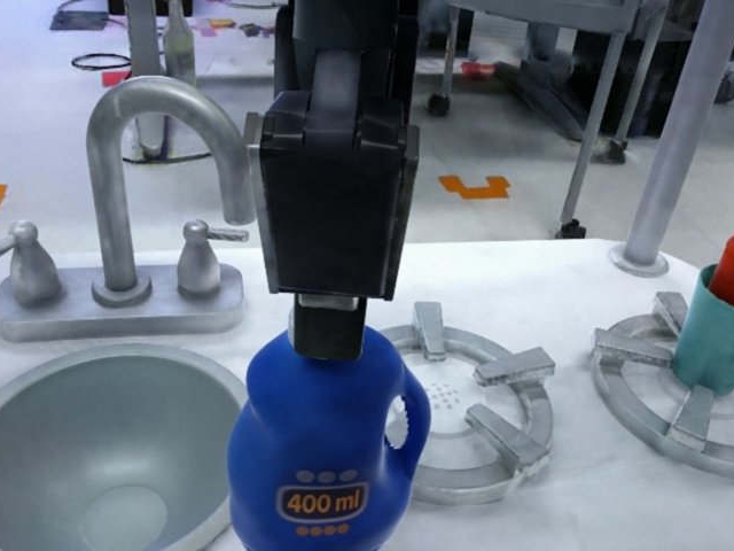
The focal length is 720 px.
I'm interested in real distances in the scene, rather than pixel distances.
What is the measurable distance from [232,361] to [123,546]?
0.12 meters

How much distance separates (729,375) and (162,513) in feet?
1.12

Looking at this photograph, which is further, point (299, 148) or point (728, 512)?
point (728, 512)

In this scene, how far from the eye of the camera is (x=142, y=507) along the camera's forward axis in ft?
1.38

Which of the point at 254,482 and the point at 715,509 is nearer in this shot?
the point at 254,482

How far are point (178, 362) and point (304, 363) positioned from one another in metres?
0.22

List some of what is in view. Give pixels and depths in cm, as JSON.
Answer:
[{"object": "faucet handle", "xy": [196, 268], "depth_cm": 45.0}, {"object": "faucet spout", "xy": [114, 237], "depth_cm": 42.9}]

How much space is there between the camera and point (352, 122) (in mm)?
139

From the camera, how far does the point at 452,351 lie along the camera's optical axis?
0.46 metres

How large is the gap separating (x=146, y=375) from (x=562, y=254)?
33.0cm

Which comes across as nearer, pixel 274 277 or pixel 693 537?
pixel 274 277

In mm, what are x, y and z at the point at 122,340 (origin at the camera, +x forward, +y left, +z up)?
(448, 155, -41)

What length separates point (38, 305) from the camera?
0.45m

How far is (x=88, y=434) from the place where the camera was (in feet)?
1.43

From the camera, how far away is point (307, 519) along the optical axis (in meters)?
0.26

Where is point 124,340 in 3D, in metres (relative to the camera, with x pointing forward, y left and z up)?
(0.449, 0.154, -0.041)

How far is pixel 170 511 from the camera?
16.53 inches

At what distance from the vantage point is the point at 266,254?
168mm
